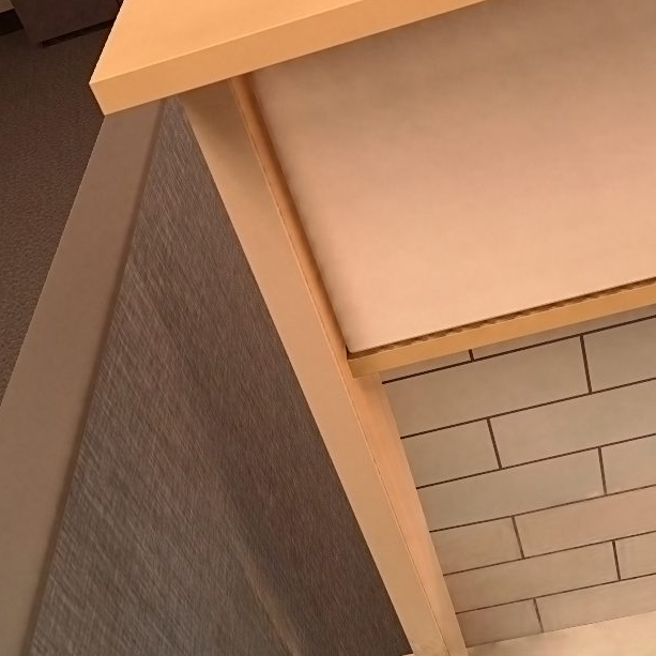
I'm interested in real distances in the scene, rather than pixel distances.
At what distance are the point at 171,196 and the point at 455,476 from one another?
0.29 m

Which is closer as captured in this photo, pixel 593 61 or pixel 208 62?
pixel 208 62

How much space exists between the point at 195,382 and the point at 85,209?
0.408 feet

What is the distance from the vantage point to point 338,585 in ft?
2.77

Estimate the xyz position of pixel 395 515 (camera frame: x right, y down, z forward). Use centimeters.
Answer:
(2.7, 7.4, 36.5)

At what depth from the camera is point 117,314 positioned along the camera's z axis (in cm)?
47.6

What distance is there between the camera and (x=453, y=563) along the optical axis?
0.51 meters

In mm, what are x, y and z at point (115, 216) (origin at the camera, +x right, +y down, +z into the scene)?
(-123, -64, 532)

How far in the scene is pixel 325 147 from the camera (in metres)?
0.28

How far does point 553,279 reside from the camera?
318mm

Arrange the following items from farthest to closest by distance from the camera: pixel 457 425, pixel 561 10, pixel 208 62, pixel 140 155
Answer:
pixel 140 155 > pixel 457 425 > pixel 561 10 > pixel 208 62

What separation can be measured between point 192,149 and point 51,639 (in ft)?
1.50

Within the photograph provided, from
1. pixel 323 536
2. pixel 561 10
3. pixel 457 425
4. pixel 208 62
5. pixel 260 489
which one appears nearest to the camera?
pixel 208 62

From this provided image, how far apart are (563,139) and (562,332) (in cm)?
14.4

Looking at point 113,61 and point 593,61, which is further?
point 593,61

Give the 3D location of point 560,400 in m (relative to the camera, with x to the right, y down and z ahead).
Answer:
(0.110, 0.035, 0.438)

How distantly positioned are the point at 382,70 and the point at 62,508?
0.690 ft

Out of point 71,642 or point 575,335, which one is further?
point 575,335

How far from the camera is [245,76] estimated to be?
27.6cm

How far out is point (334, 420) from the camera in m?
0.34

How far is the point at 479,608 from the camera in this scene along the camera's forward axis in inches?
21.10

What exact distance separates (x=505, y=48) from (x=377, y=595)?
2.805 ft

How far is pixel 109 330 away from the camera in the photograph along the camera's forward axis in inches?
17.94
